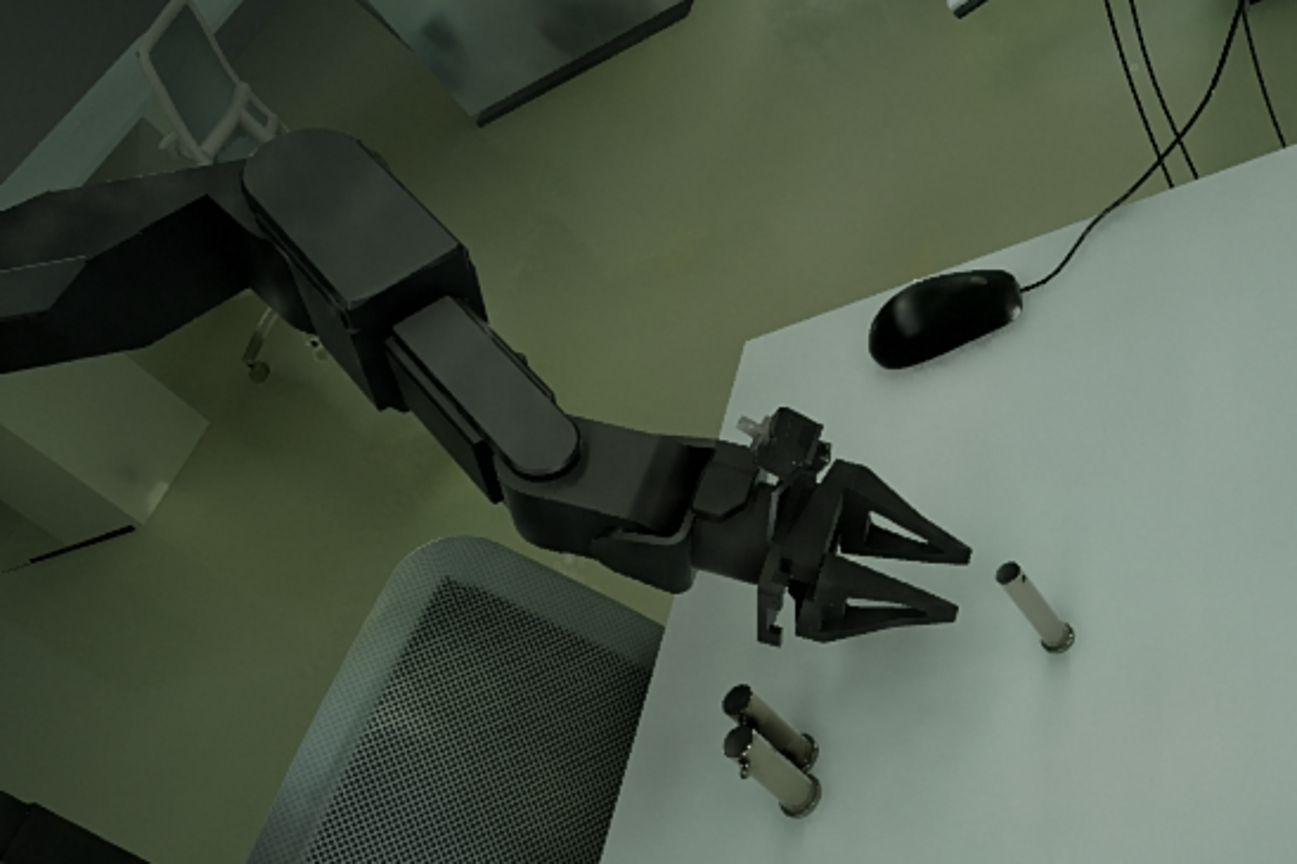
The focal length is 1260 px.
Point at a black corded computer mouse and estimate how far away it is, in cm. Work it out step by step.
Pixel: (957, 320)
Edges: (868, 344), (1017, 280)
Apparent span = √((1017 − 868)² + (344 − 280)²) = 162 px
Actual span ≈ 11.4 cm
Depth = focal length × actual span / apparent span = 1260 × 11.4 / 162 = 88.7 cm
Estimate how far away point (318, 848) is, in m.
0.720
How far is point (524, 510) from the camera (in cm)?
70.0
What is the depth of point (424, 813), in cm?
75.9
